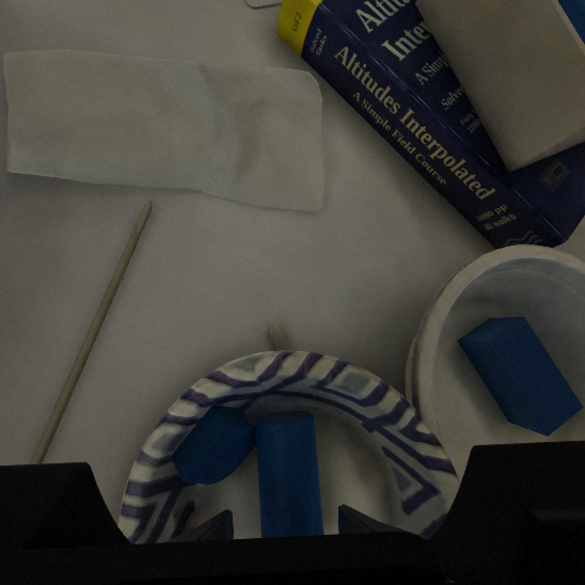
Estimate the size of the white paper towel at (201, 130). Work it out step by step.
Physical span ≈ 18.2 cm
Edge pixels: (8, 113), (321, 141)
Apparent span = √((321 - 8)² + (141 - 113)²) = 314 px
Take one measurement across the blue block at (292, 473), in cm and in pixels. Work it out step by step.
Physical span ≈ 2.8 cm
Edge pixels: (258, 475), (319, 472)
Apparent span = √((319 - 258)² + (475 - 472)²) = 61 px
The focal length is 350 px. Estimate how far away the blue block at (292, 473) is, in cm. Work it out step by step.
Distance from the camera = focal length · physical span / apparent span = 350 · 2.8 / 61 = 16.1 cm
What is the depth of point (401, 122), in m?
0.234
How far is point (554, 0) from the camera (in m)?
0.168
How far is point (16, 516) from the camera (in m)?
0.037
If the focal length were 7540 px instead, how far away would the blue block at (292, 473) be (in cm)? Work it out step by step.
Distance from the camera = focal length · physical span / apparent span = 7540 · 2.8 / 61 = 346.1 cm
